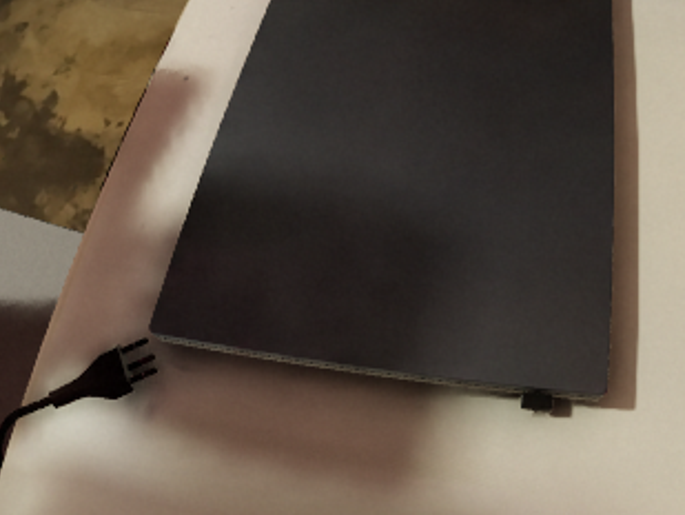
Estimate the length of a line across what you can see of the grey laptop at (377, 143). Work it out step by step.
Physical size ≈ 24.2 cm
Endpoints: (219, 126), (613, 170)
Size in the image = √((613 − 219)² + (170 − 126)²) = 396 px
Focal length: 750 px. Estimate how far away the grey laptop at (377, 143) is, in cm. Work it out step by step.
Distance = focal length × physical size / size in the image = 750 × 24.2 / 396 = 45.8 cm
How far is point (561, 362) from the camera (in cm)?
36.7
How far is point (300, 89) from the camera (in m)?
0.467
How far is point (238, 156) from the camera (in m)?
0.440
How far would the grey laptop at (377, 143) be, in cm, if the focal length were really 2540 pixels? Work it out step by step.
Distance = focal length × physical size / size in the image = 2540 × 24.2 / 396 = 155.2 cm
